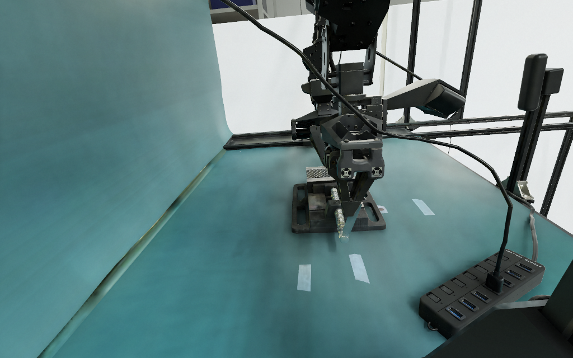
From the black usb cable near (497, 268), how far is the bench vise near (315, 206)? About 0.276 m.
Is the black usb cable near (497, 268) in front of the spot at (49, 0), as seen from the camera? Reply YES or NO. YES
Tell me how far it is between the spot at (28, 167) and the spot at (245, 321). ~0.322 m
